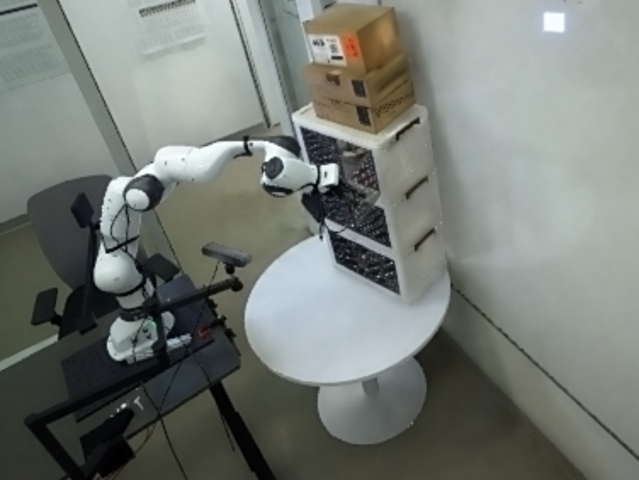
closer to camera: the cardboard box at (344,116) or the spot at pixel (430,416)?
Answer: the cardboard box at (344,116)
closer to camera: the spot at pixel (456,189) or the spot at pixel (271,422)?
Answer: the spot at pixel (456,189)
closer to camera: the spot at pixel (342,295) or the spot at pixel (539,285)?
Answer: the spot at pixel (539,285)
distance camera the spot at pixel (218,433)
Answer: about 10.2 ft
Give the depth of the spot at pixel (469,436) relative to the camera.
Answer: about 8.9 ft
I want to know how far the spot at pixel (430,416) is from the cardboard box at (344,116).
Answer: about 5.3 ft
